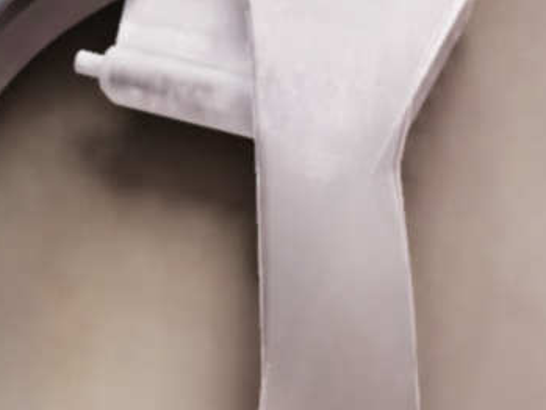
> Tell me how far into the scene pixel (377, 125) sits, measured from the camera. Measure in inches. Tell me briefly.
Close to 5 in.
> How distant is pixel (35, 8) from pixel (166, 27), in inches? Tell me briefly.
Somewhere around 1 in.
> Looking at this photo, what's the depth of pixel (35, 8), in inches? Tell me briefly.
Maybe 6 in.
